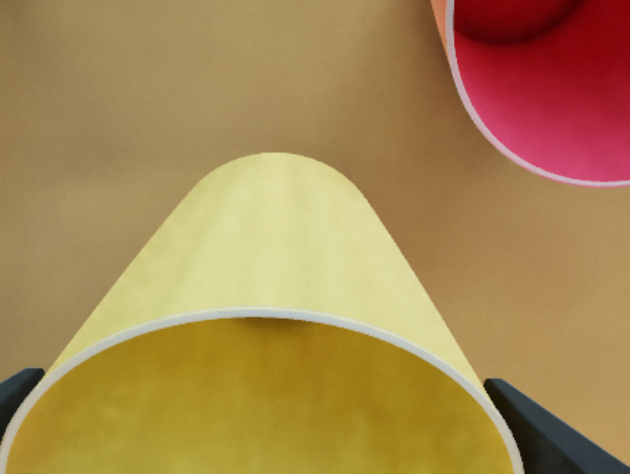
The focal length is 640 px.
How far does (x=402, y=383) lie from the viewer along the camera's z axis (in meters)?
0.145

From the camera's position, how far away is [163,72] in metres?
0.210

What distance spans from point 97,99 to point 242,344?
100mm

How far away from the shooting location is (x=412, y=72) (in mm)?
214

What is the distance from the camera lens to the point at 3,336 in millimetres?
259

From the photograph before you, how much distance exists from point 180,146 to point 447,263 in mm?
110

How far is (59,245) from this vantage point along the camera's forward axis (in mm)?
240

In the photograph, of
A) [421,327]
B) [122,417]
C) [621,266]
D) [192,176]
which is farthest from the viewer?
[621,266]

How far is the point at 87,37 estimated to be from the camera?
0.204 meters

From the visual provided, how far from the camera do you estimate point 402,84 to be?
216mm

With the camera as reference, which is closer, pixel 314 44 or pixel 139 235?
pixel 314 44

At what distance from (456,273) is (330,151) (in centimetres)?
7.2

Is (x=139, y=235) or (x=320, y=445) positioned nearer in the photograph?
(x=320, y=445)

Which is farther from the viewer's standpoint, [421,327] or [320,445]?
[320,445]

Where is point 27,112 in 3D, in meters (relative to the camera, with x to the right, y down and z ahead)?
(-0.097, -0.042, 0.215)

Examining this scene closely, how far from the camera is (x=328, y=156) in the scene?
22.7cm

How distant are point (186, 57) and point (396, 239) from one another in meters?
0.100

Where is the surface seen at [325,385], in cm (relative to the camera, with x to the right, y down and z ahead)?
(0.3, 3.8, 16.3)

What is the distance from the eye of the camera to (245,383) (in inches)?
6.51

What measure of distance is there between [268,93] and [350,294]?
142mm

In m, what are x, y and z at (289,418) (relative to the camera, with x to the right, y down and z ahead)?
(-0.006, 0.045, 0.158)

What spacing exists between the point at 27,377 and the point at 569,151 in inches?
4.96

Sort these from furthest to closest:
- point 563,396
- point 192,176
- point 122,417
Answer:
point 563,396 > point 192,176 > point 122,417
